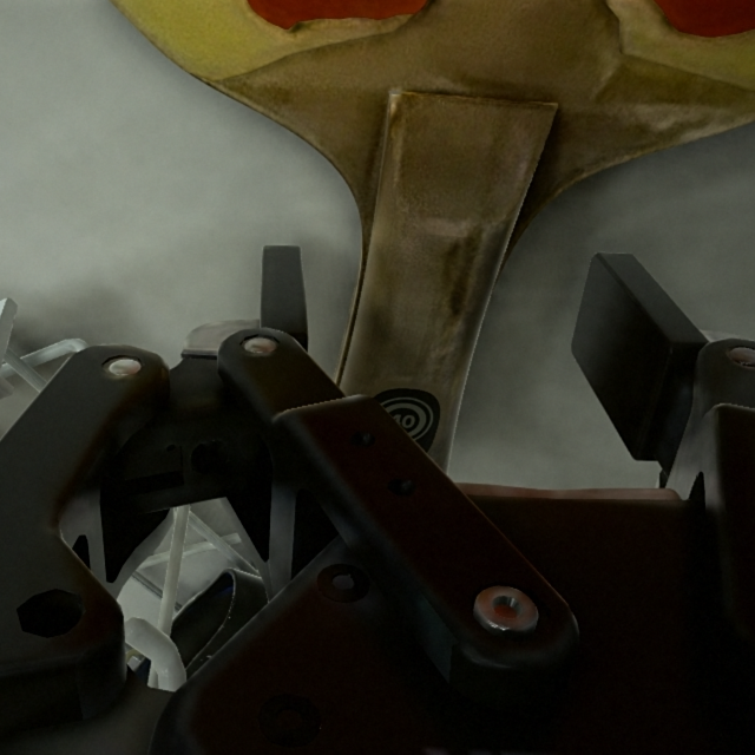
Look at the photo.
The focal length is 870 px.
1. Which is more near to the fingers, pixel (674, 208) or pixel (336, 195)?
A) pixel (336, 195)
B) pixel (674, 208)
A
